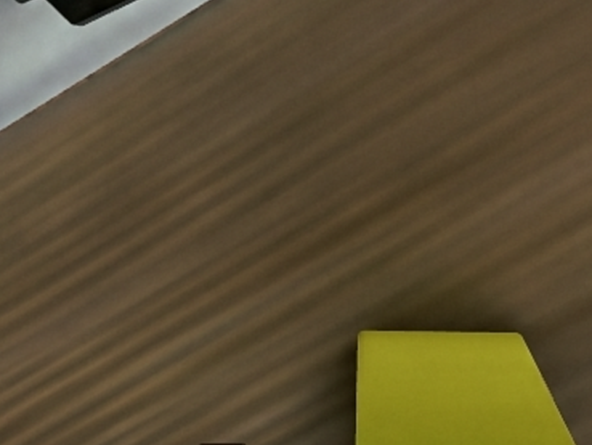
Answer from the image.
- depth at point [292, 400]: 8.3 in
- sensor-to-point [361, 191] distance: 8.0 in
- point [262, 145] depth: 7.9 in
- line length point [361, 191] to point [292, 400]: 1.7 in
